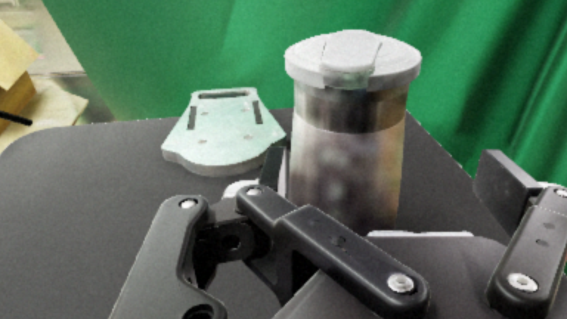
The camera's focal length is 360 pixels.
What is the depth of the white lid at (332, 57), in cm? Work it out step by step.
Actual size ≈ 8.3 cm
Edges: (285, 55), (420, 63)
Size in the image = √((420 - 285)² + (63 - 55)²) = 135 px
Distance = focal length · actual size / size in the image = 360 · 8.3 / 135 = 22.1 cm
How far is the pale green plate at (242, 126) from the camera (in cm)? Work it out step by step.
Actual size ≈ 17.8 cm
Edges: (168, 136), (281, 128)
Size in the image = √((281 - 168)² + (136 - 128)²) = 113 px
Distance = focal length · actual size / size in the image = 360 · 17.8 / 113 = 56.7 cm
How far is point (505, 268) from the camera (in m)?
0.077
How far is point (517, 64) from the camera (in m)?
0.631
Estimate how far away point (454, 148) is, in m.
0.749
